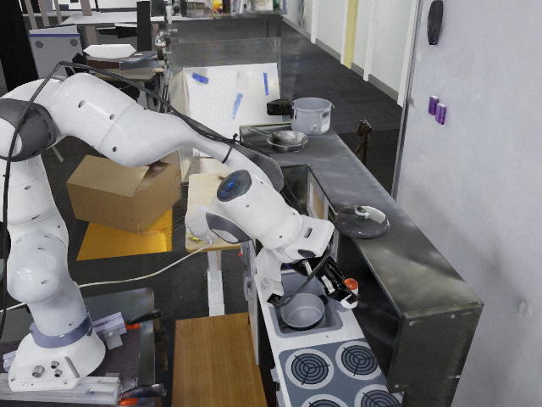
line length pixel (66, 304) to the grey pot @ (306, 112): 83.0 centimetres
proximity winner pixel (79, 310) vs the grey pot @ (306, 112): pixel (79, 310)
sensor-to-glass pot lid @ (369, 221) distance: 91.5 centimetres
